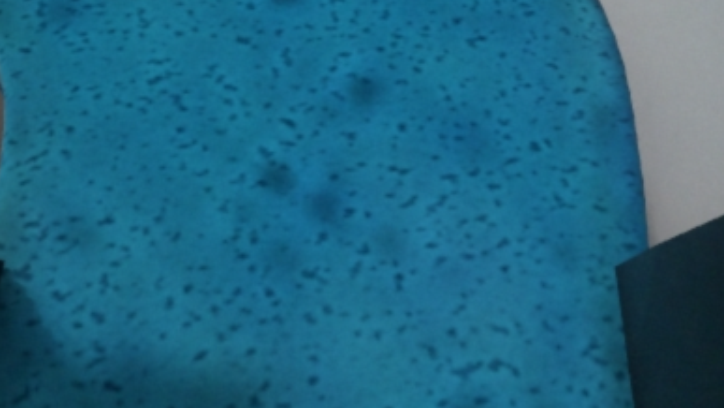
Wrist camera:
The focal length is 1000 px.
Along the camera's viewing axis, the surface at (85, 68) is ten centimetres out.
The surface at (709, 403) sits seven centimetres from the camera.
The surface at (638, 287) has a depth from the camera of eight centimetres.
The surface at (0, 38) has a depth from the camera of ten centimetres.
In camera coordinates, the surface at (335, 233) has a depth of nine centimetres.
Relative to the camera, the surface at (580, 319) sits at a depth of nine centimetres.
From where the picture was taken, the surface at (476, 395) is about eight centimetres away.
